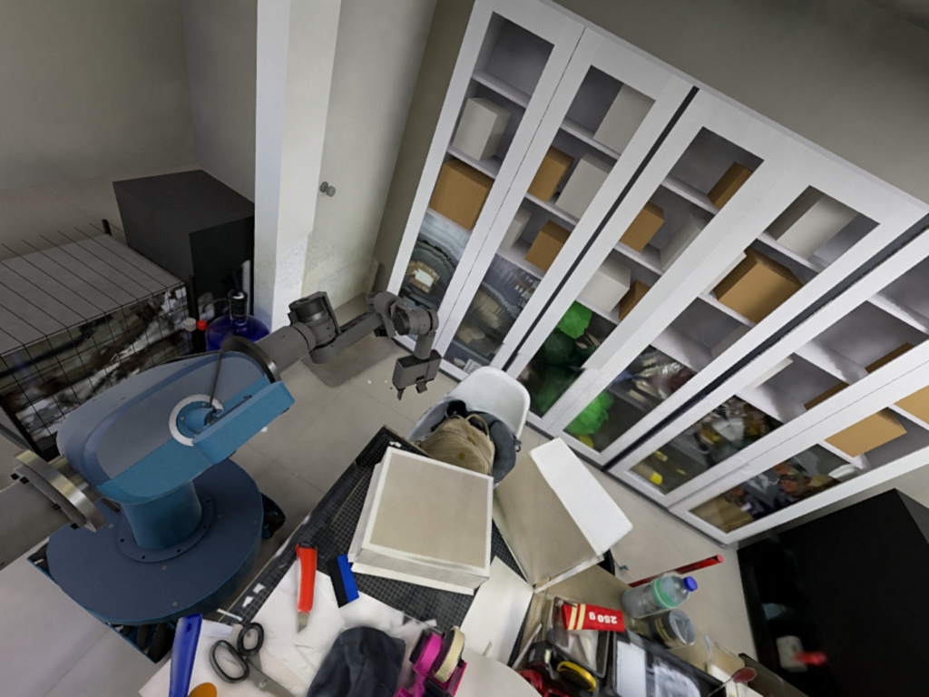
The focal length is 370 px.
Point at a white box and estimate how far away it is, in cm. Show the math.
Location: (433, 537)
Endpoints: (363, 506), (490, 544)
Size in pixels = sqrt((490 - 363)**2 + (544 - 506)**2) = 133 px
Actual size ~ 33.4 cm
Depth = focal length * actual size / size in pixels = 370 * 33.4 / 133 = 92.9 cm
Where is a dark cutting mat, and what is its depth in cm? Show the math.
Location: (317, 527)
Endpoints: (303, 521), (342, 554)
Size in pixels = sqrt((342 - 303)**2 + (554 - 521)**2) = 51 px
Actual size ~ 12.5 cm
Depth = focal length * actual size / size in pixels = 370 * 12.5 / 51 = 90.7 cm
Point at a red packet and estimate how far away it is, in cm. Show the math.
Location: (590, 616)
Endpoints: (561, 616), (623, 618)
Size in pixels = sqrt((623 - 561)**2 + (618 - 616)**2) = 62 px
Actual size ~ 15.3 cm
Depth = focal length * actual size / size in pixels = 370 * 15.3 / 62 = 91.3 cm
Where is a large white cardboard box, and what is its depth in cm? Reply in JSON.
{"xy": [563, 518], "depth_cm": 85.5}
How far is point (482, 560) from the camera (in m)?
0.887
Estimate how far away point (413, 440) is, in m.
1.569
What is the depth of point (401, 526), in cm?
87.0
